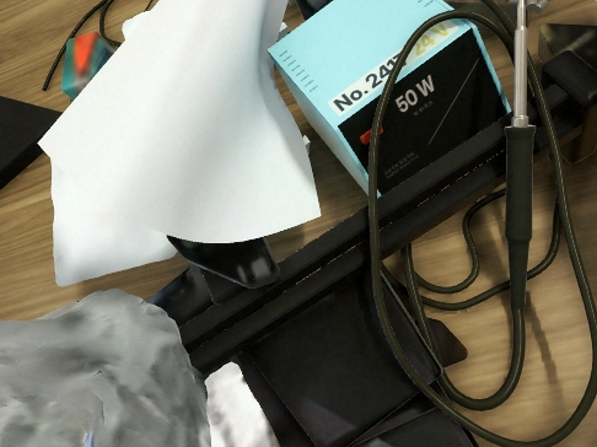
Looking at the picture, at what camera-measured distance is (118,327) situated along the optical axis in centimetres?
27.1

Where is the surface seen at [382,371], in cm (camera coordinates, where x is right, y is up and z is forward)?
(5.3, -9.3, 31.0)

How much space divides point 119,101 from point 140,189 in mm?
62

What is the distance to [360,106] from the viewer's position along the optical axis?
0.318 metres

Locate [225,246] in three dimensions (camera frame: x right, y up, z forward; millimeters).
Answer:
(-46, -14, 315)

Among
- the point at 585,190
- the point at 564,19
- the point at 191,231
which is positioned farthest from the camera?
the point at 564,19

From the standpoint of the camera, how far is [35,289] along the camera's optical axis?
48.7 centimetres

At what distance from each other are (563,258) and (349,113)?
170 mm

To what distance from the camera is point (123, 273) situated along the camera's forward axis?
1.493 ft

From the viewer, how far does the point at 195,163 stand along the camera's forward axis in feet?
0.904

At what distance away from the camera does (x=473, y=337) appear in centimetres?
32.4

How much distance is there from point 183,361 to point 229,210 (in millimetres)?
85

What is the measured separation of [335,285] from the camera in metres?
0.323

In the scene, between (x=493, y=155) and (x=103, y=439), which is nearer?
(x=103, y=439)

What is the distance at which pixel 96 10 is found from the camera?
653 millimetres

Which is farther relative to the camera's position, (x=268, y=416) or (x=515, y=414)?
(x=268, y=416)

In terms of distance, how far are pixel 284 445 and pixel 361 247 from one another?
14.1 cm

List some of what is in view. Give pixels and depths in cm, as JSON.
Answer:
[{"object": "curled white paper sheet", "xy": [172, 125], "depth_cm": 27.1}, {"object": "soldering iron", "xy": [517, 225], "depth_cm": 29.7}]
